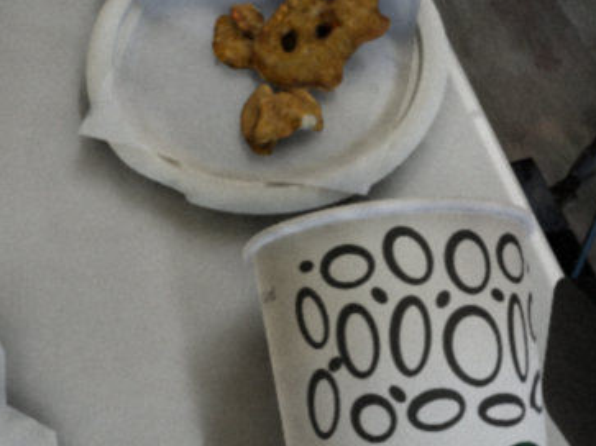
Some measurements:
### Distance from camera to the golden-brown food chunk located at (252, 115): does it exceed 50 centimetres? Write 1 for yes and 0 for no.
0

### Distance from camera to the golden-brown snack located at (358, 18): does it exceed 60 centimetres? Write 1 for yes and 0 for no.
0

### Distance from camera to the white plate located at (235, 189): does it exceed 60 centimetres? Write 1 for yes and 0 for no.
0

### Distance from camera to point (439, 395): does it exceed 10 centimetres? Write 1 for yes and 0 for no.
1

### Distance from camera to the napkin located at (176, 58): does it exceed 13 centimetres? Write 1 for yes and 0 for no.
1

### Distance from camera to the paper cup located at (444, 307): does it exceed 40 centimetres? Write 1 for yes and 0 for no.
0

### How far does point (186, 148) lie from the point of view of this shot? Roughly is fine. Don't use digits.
Twenty-five centimetres

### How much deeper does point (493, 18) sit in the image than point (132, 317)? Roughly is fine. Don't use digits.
One hundred fourteen centimetres

